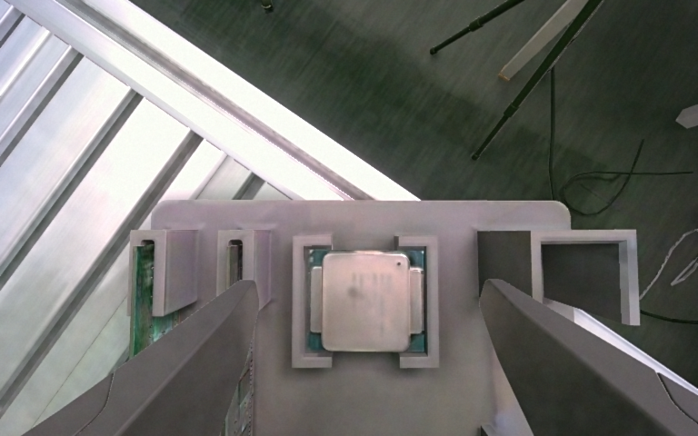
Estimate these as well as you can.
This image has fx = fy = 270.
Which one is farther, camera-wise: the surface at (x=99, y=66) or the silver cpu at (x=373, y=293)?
the surface at (x=99, y=66)
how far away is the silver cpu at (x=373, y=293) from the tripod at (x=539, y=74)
approx. 81.3 centimeters
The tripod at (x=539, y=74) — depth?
approx. 66.6 centimeters
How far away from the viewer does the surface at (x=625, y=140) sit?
approx. 98.5 centimeters
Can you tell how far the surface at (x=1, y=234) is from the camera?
approx. 14.2 centimeters
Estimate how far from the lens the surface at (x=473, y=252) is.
approx. 13.4 centimeters
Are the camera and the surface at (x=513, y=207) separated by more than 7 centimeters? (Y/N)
Y
